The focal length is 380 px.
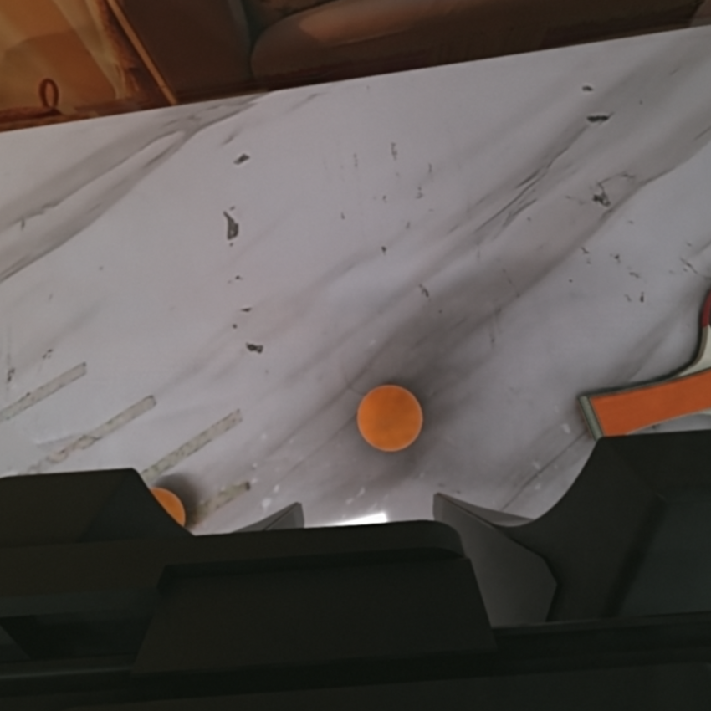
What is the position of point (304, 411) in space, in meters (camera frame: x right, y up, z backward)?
(-0.034, -0.037, -0.262)

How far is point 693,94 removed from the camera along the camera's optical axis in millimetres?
297

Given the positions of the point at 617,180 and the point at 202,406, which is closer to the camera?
the point at 202,406

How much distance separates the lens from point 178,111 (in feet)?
1.011

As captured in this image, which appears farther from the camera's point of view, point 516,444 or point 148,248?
point 148,248

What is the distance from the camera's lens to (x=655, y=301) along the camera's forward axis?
268 millimetres

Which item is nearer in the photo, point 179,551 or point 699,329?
point 179,551

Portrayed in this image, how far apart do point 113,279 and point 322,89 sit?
223 mm

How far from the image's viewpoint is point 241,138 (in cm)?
30.2

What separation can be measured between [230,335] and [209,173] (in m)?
0.132

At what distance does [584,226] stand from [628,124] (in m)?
0.098

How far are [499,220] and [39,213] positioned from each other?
0.352m

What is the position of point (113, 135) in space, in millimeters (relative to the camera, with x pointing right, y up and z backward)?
(-195, 178, -306)

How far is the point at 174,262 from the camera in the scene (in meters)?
0.284

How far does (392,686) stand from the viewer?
0.093ft

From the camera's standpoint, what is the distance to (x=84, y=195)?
0.297 meters

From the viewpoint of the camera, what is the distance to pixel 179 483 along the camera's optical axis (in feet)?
0.839
